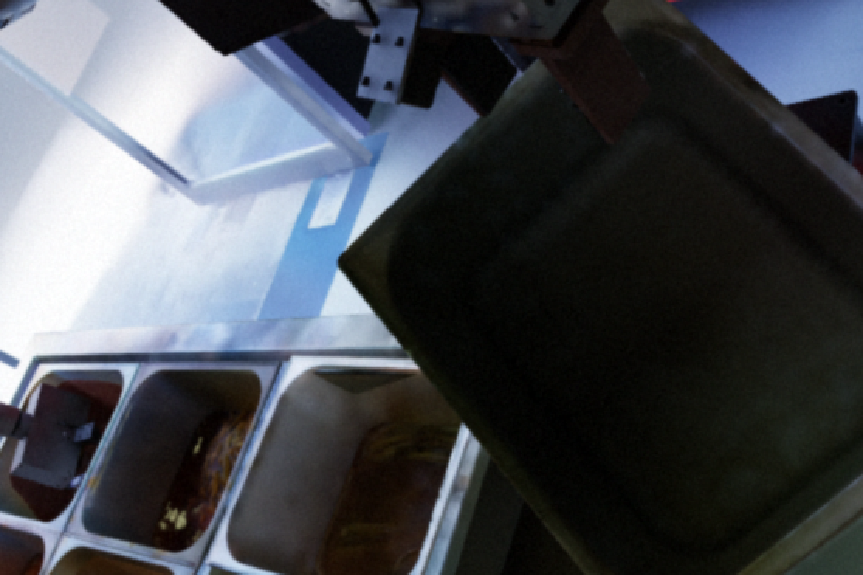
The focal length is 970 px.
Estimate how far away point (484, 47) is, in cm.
42.9
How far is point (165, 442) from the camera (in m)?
1.429
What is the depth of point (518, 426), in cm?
64.5
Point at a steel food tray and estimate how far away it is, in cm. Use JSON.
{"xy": [160, 512], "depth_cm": 141.5}
